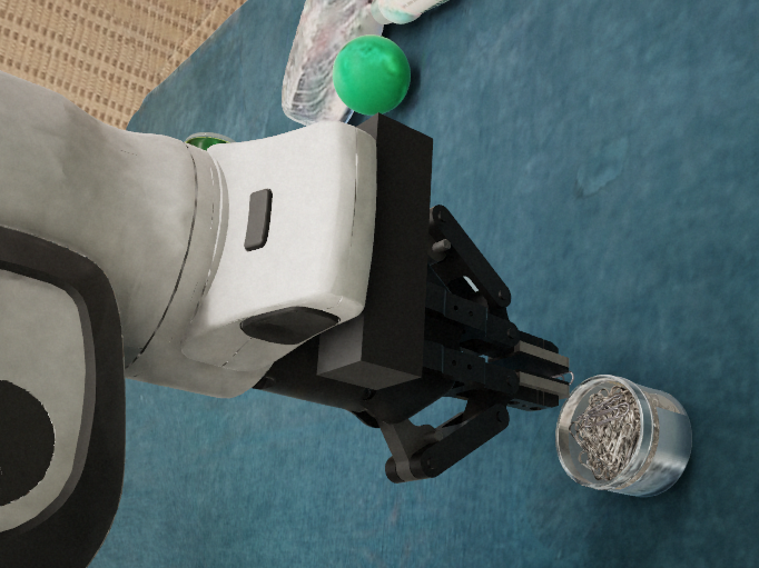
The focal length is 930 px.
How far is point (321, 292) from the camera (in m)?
0.281
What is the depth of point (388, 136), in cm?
32.3
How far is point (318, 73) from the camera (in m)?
0.780
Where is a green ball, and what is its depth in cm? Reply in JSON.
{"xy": [372, 79], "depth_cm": 72.8}
